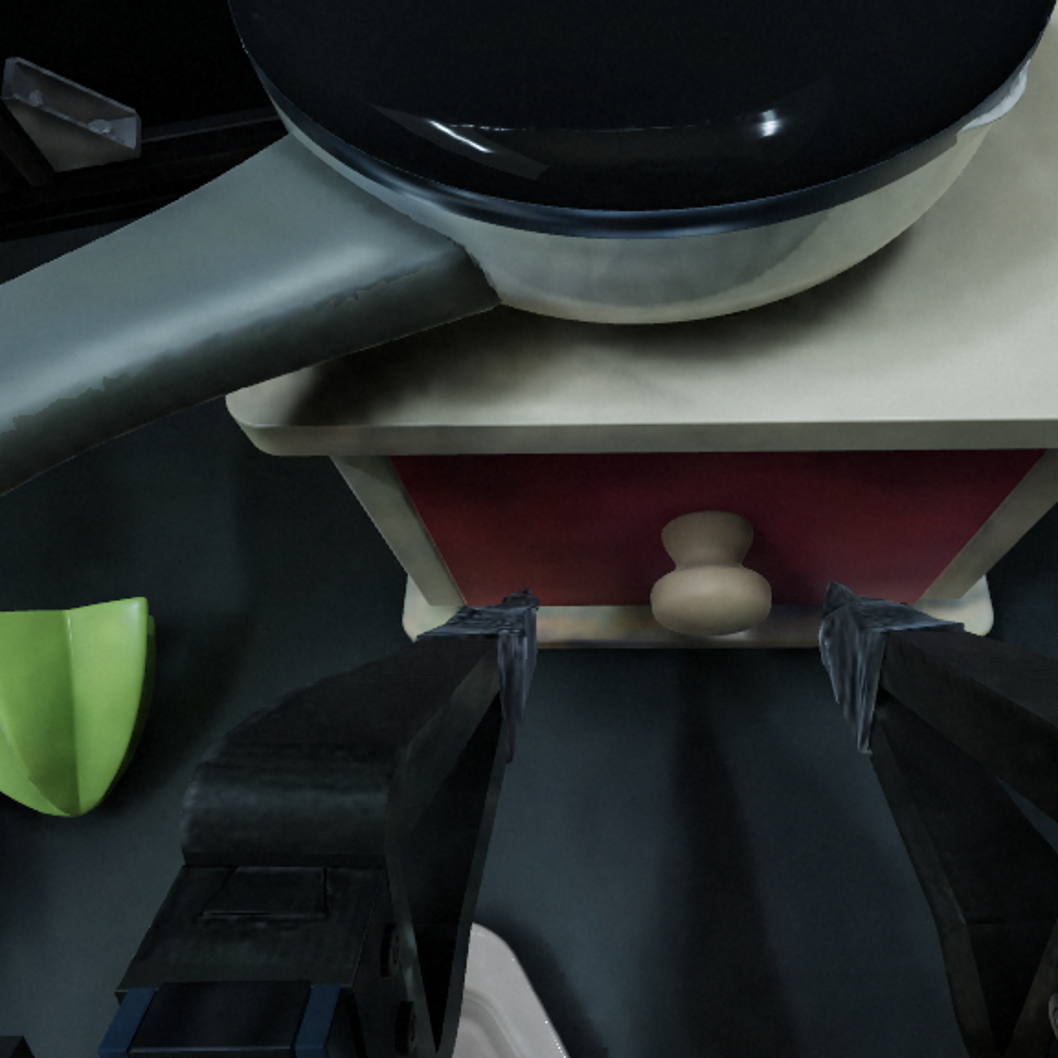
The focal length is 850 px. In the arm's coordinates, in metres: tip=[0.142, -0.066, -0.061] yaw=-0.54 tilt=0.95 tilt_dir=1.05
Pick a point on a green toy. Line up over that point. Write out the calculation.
Green toy: pixel (17, 695)
Going straight down, the gripper lands at: (674, 613)
Offset right in the picture ≈ -0.140 m
Offset up in the picture ≈ -0.008 m
Picture right, in the arm's axes = (cos(yaw), sin(yaw)) = (cos(-0.54), sin(-0.54)) = (0.858, -0.514)
Picture up, in the arm's axes = (-sin(yaw), cos(yaw)) = (0.514, 0.858)
Move = offset right × picture right + offset up × picture up = -0.140 × (0.858, -0.514) + (-0.008) × (0.514, 0.858) = (-0.124, 0.065) m
Goal = tip + move = (0.142, -0.066) + (-0.124, 0.065) = (0.018, -0.001) m
Distance to move = √((-0.124)² + 0.065²) = 0.140 m
Lined up before the move (within 0.02 m)? 0.140 ≥ 0.02, so no
